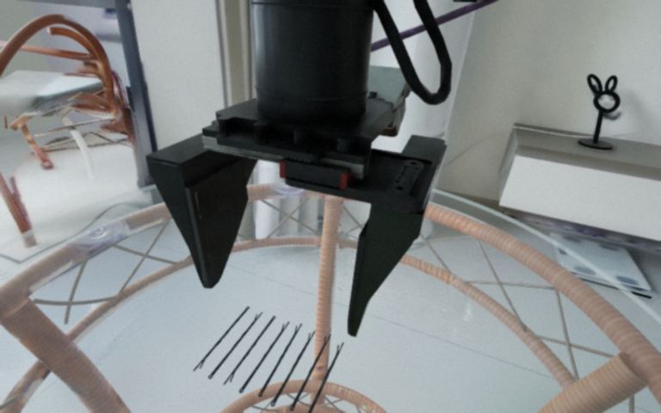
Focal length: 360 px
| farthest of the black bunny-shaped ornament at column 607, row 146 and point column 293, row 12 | The black bunny-shaped ornament at column 607, row 146 |
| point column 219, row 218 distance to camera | 209 millimeters |
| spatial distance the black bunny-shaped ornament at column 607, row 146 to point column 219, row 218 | 1283 millimeters |
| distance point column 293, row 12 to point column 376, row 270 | 113 millimeters |
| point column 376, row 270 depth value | 160 millimeters |
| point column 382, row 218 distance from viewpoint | 147 millimeters |
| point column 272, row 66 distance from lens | 159 millimeters |
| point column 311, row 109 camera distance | 163 millimeters |
